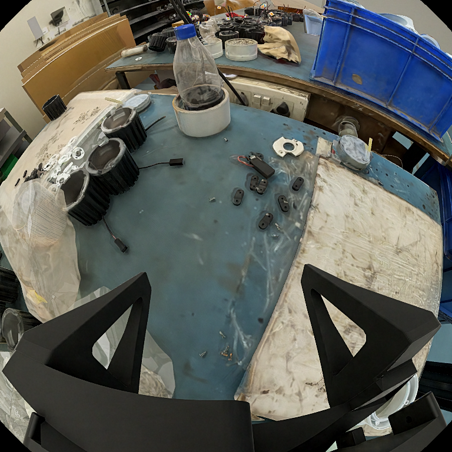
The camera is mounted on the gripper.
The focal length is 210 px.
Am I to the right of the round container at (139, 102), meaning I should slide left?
yes
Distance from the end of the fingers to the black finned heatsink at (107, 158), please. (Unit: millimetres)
~254 mm
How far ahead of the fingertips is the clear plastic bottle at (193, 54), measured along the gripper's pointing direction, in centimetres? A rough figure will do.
~17 cm
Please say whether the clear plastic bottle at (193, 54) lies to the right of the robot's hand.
no
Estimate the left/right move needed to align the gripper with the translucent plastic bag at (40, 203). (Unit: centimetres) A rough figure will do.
19 cm to the left
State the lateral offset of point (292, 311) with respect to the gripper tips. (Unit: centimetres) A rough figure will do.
7 cm to the right
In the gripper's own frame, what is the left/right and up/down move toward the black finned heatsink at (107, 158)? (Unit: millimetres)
163 mm to the left, then 47 mm up
